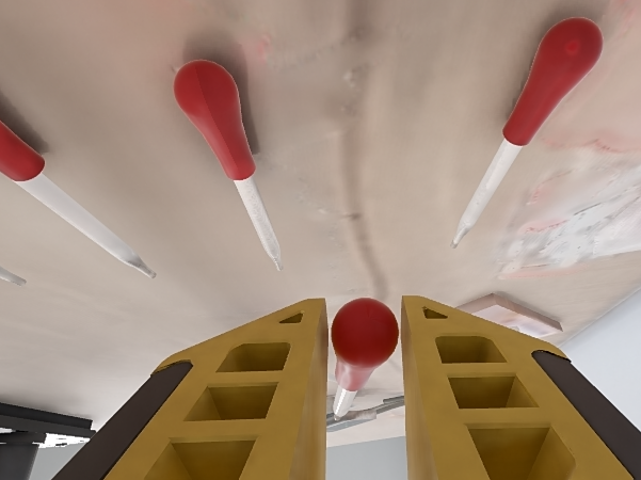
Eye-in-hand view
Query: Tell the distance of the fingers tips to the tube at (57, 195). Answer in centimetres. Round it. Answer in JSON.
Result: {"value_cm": 11}
